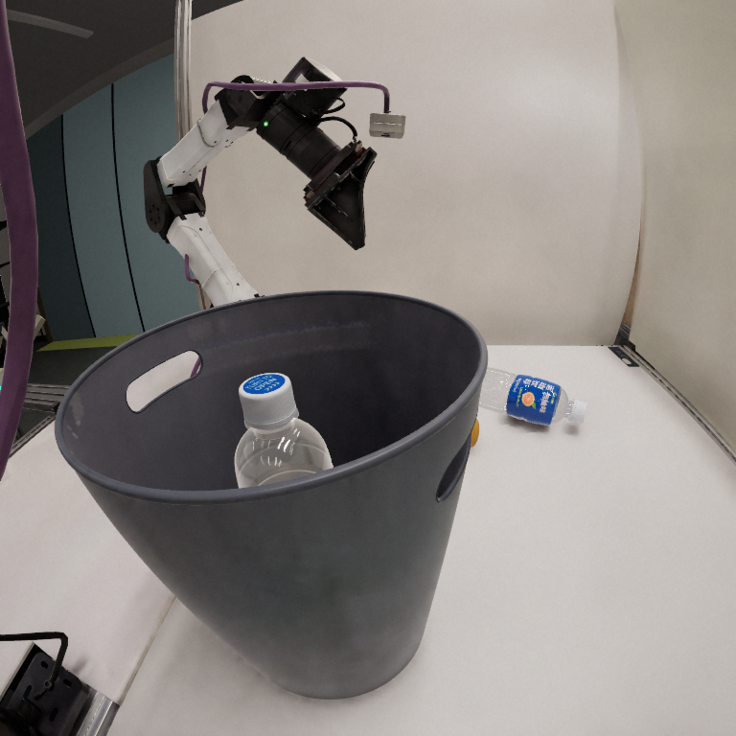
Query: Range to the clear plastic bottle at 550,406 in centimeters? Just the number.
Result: 45.4
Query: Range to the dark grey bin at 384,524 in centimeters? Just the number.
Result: 9.7
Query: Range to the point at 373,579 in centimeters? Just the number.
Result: 10.9
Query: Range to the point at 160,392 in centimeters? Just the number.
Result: 65.6
